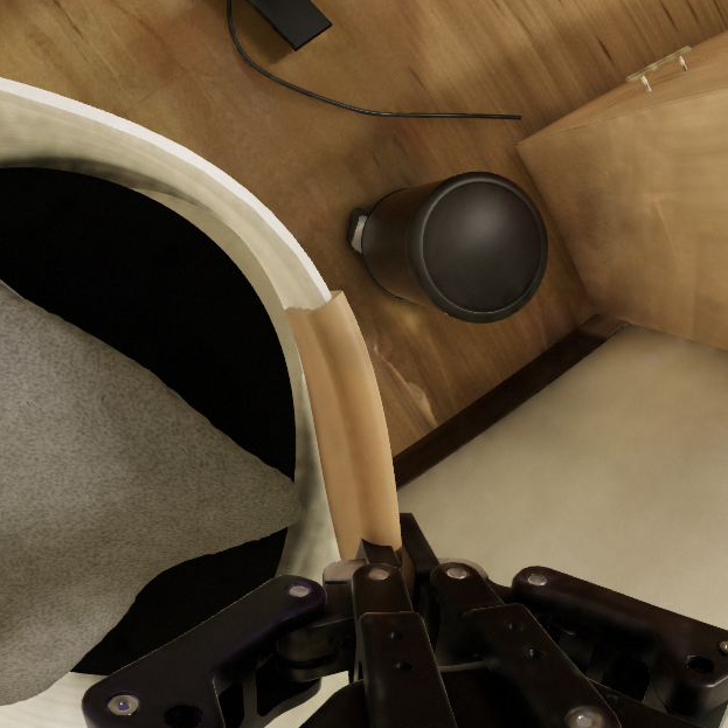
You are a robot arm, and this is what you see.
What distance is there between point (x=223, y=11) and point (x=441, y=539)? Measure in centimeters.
93.6 cm
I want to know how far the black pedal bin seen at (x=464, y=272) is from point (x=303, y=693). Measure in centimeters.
65.6 cm
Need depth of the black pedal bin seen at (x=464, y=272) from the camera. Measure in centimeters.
71.8 cm
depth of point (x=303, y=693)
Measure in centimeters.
10.6 cm
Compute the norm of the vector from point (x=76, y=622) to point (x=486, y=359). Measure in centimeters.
92.9 cm
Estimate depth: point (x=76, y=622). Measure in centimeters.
24.4 cm
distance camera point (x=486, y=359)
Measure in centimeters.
107.6 cm
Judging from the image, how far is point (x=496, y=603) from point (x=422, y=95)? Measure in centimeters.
99.3 cm
